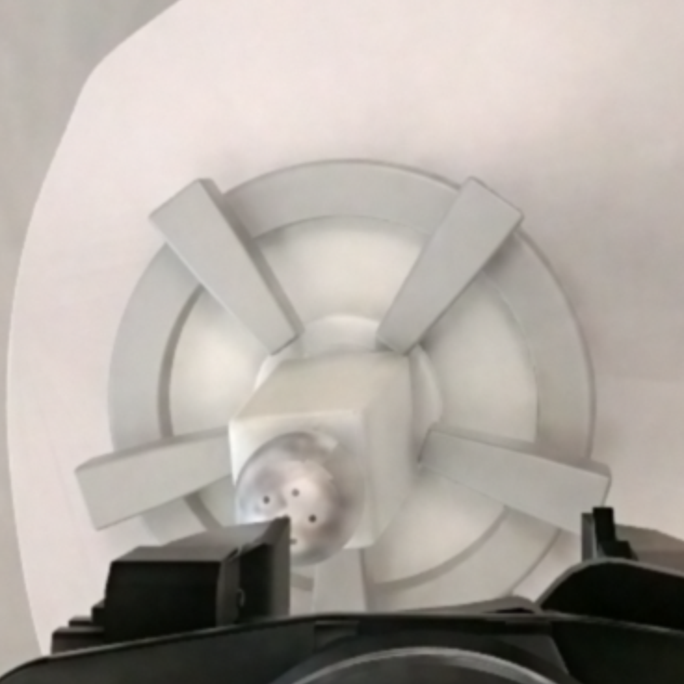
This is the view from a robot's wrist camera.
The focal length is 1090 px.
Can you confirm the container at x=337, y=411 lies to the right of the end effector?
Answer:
no
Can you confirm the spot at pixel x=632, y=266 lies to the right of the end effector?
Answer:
yes
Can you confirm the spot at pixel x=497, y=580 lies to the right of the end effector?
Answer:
yes
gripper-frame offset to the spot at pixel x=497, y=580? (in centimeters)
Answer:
right by 1.5 centimetres; down by 2.0 centimetres; forward by 10.3 centimetres
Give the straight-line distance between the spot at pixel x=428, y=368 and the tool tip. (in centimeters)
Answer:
approximately 10.1 centimetres
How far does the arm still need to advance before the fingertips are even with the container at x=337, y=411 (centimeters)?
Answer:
approximately 3.6 centimetres
